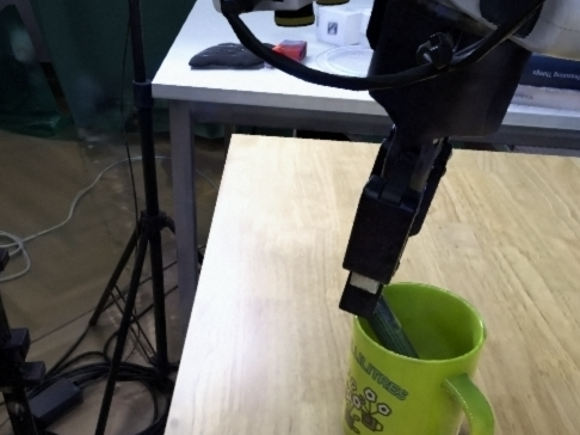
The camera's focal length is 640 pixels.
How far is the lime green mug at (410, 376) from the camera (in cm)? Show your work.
Physical span: about 8.3 cm
Opposite edges: (347, 369), (474, 383)
Span in pixels = sqrt((474 - 347)^2 + (383 - 369)^2) = 128 px
Depth = focal length * physical span / span in pixels = 640 * 8.3 / 128 = 41.5 cm
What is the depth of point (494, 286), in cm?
63.7
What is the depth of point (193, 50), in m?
1.08
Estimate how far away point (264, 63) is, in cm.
106.0
